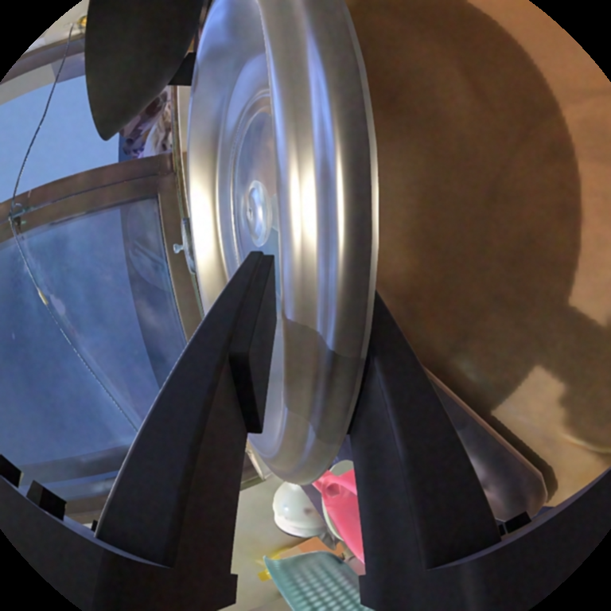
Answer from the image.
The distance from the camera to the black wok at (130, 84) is 15.0 cm.
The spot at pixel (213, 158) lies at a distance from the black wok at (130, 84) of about 13.2 cm.
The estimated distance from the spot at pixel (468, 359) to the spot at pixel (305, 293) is 9.4 cm.
